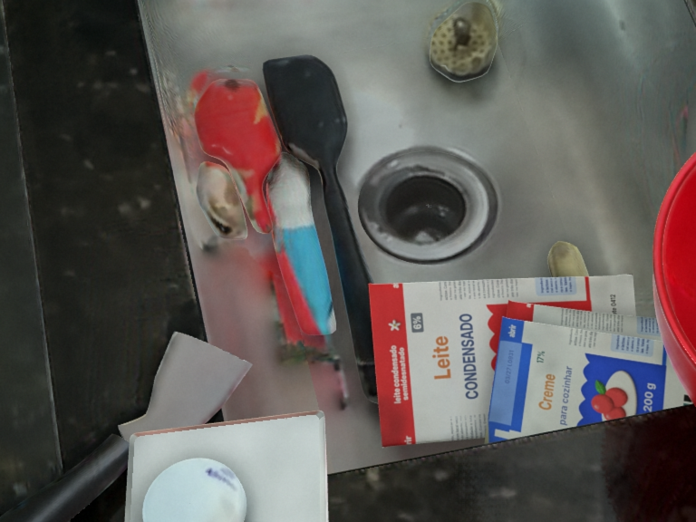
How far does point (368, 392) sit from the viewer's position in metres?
1.079

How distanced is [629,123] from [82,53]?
38.3cm

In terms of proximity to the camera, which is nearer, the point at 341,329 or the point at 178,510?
the point at 178,510

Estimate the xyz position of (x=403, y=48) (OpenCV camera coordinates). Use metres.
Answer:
(0.040, -0.153, 1.273)

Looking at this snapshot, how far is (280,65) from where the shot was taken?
4.035 feet

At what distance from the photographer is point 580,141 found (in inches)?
48.04

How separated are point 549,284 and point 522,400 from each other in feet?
0.331

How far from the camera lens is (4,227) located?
939mm

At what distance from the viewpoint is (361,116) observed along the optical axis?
1237 mm

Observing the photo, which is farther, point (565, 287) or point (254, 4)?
point (254, 4)

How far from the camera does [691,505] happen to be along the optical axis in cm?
85.8

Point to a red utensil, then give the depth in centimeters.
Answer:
(251, 132), 118.0 centimeters

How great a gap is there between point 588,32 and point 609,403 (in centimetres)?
31.7

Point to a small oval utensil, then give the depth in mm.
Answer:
(217, 209), 1125 mm

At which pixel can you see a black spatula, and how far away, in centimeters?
(296, 106), 120.2 centimeters

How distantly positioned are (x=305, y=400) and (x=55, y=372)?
24.2cm

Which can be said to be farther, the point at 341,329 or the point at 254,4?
the point at 254,4

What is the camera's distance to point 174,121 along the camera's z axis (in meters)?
1.204

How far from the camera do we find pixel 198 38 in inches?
49.99

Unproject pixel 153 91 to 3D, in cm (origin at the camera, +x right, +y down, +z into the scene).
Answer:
(-11.0, -9.6, 100.6)

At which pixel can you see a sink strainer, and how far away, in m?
(463, 40), 1.237 m
